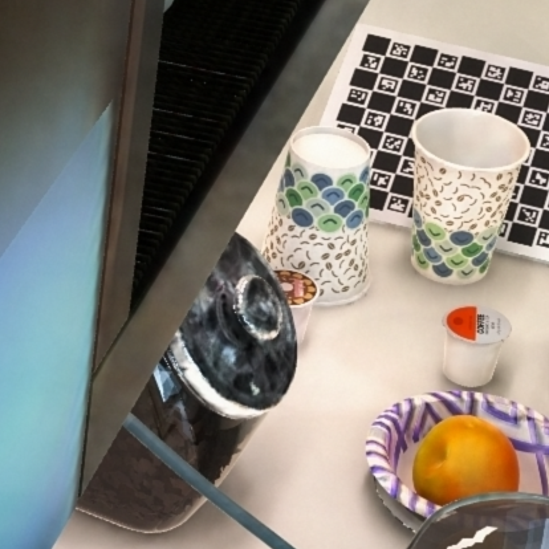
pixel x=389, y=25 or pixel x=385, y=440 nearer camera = pixel x=385, y=440
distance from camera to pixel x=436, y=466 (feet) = 6
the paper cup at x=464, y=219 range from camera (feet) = 7
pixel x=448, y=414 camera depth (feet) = 7
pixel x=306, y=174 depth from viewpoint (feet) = 7
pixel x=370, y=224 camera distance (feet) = 8
